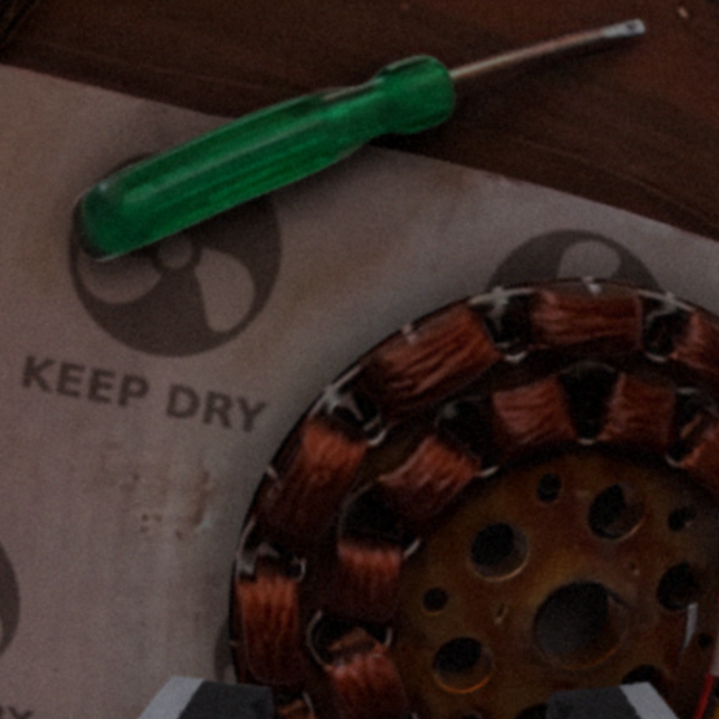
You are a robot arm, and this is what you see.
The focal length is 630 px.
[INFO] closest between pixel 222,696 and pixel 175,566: pixel 222,696
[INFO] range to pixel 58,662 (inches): 4.6
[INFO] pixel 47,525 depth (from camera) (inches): 4.6
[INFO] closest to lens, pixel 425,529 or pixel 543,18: pixel 425,529
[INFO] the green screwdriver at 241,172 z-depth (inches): 4.4
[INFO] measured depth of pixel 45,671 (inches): 4.5
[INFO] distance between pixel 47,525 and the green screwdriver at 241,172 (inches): 3.2
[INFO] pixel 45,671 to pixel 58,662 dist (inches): 0.2
